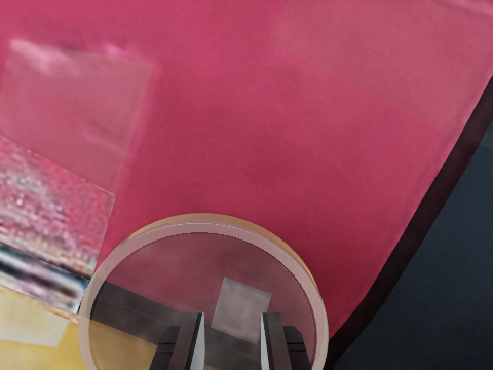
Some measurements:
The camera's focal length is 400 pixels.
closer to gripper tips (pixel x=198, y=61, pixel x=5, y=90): pixel x=198, y=61
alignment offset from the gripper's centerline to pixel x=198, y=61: left: 12 mm / up: 102 mm
